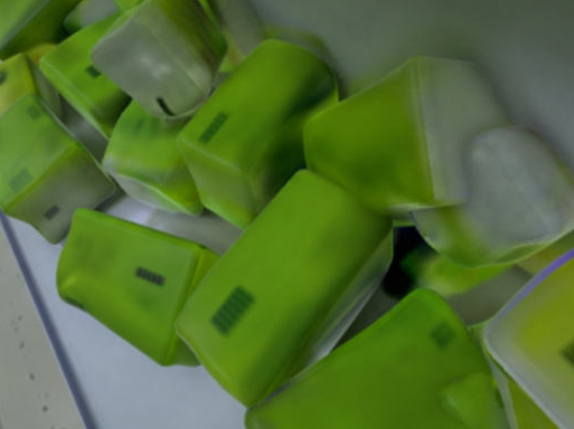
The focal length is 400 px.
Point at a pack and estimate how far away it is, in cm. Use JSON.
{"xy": [157, 57], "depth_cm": 23.1}
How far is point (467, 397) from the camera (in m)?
0.156
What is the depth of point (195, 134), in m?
0.234
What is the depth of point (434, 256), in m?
0.262
